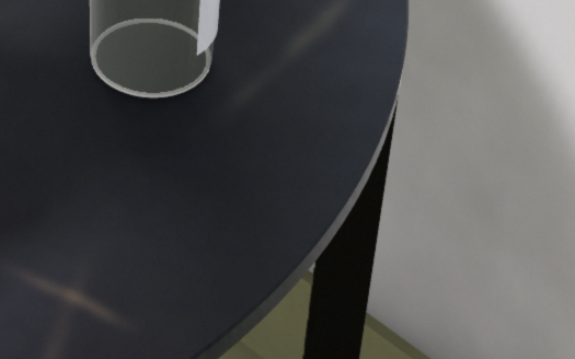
(1) is the camera less than 0.4 metres away from the point at (64, 79)
Format: JSON
Solution: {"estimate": false}
(2) Tell me how far into the scene the point at (53, 233) sits, measured from the camera. Give it in m. Roughly is fine. Format: JSON
Solution: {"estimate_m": 0.84}
(3) In this picture, how far from the camera is the point at (41, 198)? Give it in m. Roughly is fine. Format: JSON
Solution: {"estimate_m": 0.85}
